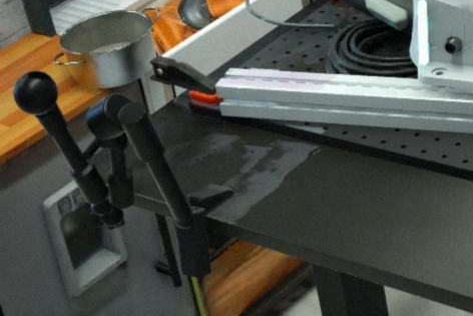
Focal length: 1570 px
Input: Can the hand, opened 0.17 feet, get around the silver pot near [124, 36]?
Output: no
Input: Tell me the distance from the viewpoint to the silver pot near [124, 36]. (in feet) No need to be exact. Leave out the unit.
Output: 7
